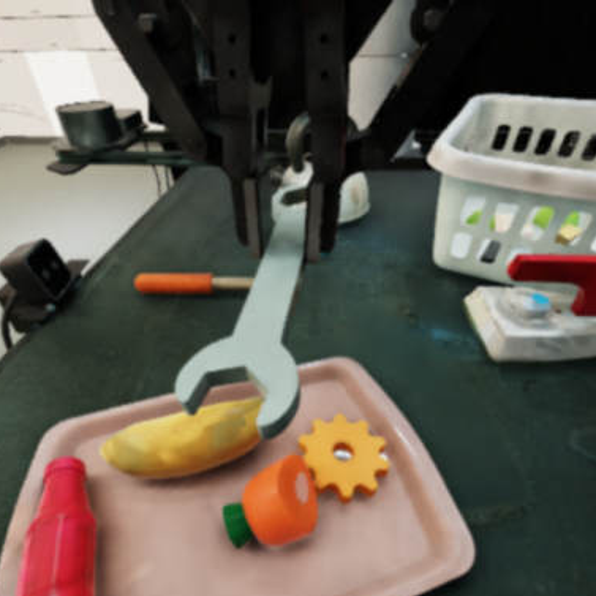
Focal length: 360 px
<question>What would you say the width of the orange toy @ [286, 516] is?</question>
<answer>Approximately 3.5 cm.</answer>
<question>how far apart the yellow toy @ [127, 454] and the orange toy @ [286, 516]</question>
<answer>Approximately 9.2 cm.</answer>
<question>Next: overall length of the orange toy @ [286, 516].</question>
<answer>Approximately 5.0 cm.</answer>
<question>I'd like the distance from the camera to the yellow gear @ [358, 437].</question>
<answer>Approximately 22.0 cm.</answer>
<question>depth from camera for the orange toy @ [286, 516]</question>
<answer>Approximately 16.4 cm.</answer>
